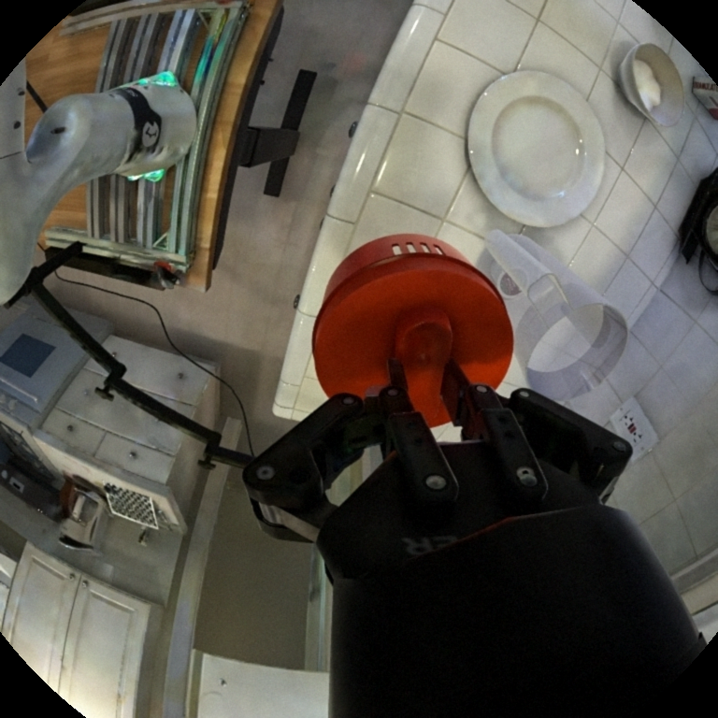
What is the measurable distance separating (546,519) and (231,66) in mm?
591

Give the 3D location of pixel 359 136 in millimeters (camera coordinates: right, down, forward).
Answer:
(1, -263, 303)

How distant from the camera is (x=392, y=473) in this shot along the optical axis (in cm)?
8.6

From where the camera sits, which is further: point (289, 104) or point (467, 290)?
point (289, 104)

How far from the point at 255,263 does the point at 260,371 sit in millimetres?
695

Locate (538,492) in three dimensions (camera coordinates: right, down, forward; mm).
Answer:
(46, 34, 65)

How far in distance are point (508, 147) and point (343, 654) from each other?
445 mm

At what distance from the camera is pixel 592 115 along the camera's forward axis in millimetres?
228

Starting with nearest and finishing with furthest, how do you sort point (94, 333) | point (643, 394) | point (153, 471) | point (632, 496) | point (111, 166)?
point (111, 166)
point (632, 496)
point (643, 394)
point (153, 471)
point (94, 333)

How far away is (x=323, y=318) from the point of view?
0.544 ft

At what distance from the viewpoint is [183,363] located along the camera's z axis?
1570mm

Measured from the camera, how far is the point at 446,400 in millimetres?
156

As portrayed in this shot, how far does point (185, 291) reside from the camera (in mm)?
1440

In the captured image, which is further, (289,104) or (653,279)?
(289,104)

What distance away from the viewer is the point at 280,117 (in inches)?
37.00

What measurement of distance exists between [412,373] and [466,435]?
0.048m

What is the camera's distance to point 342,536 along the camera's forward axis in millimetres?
65
